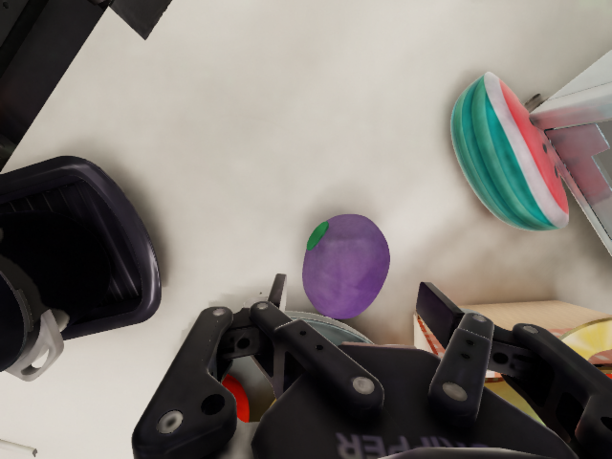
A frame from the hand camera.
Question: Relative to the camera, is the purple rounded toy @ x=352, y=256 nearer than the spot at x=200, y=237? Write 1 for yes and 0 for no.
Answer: 1

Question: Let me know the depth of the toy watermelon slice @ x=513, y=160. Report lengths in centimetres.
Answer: 15.9 centimetres from the camera.

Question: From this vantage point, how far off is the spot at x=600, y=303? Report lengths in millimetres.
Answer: 236 millimetres or so.

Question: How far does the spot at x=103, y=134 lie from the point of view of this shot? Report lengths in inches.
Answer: About 8.3 inches from the camera.

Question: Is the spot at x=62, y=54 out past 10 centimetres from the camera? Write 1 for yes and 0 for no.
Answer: 1

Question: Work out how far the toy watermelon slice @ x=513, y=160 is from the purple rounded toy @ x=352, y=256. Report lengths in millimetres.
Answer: I get 124 millimetres.

